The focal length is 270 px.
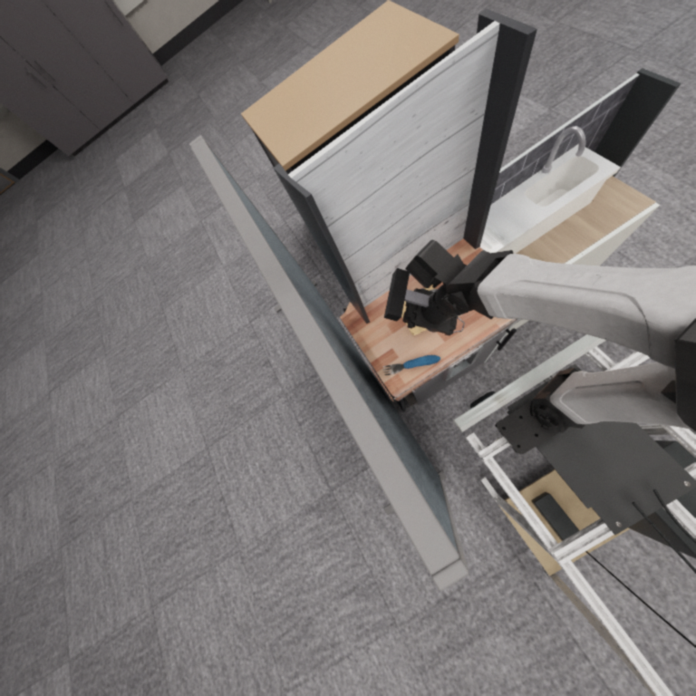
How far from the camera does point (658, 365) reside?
27.3 cm

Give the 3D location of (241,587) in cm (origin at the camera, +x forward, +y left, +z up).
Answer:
(117.6, 45.7, -102.8)

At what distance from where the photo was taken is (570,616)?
882 mm

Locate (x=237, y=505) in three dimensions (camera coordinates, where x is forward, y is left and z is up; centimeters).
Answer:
(128.8, 51.7, -73.8)

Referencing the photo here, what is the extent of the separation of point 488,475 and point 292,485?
2.719 feet

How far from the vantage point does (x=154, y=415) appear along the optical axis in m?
1.58

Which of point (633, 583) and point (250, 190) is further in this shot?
point (250, 190)

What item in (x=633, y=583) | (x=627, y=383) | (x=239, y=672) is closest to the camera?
(x=627, y=383)

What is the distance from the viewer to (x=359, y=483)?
1.17m

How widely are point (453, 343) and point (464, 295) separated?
0.30 metres

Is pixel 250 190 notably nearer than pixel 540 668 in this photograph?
No

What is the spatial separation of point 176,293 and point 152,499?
123.2 cm

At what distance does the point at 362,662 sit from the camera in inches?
39.02

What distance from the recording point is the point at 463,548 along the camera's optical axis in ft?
3.31

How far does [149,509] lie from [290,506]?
0.79 meters

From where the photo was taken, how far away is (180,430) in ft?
4.92

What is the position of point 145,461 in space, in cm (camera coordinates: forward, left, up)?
(150.1, 110.8, -62.2)

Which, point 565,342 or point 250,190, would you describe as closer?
point 565,342

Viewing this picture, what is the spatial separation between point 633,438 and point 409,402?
2.422 ft

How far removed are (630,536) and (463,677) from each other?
2.363 feet

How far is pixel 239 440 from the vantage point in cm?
138.4

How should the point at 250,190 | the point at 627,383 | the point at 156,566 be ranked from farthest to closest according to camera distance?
the point at 250,190
the point at 156,566
the point at 627,383

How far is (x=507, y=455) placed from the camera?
105.7 cm
